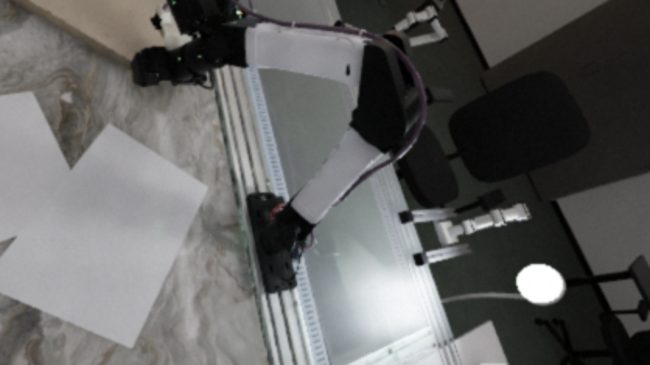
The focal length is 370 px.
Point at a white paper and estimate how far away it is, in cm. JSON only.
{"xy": [118, 222], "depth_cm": 57.7}
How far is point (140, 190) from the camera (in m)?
0.62
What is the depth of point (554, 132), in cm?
178.4
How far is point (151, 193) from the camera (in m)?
0.63
